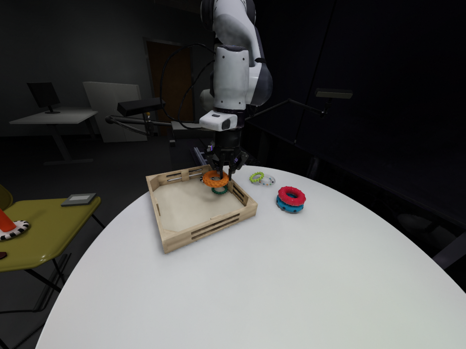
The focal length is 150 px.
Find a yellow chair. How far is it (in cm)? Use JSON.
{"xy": [54, 238], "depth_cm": 70.9}
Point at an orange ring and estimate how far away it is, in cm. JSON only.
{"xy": [223, 183], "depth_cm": 49.4}
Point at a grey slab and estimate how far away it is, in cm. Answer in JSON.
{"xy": [84, 197], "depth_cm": 92.9}
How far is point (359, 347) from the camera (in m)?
0.27
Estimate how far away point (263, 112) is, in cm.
132.3
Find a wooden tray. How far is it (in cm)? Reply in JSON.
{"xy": [177, 208], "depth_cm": 50.9}
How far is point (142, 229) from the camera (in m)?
0.43
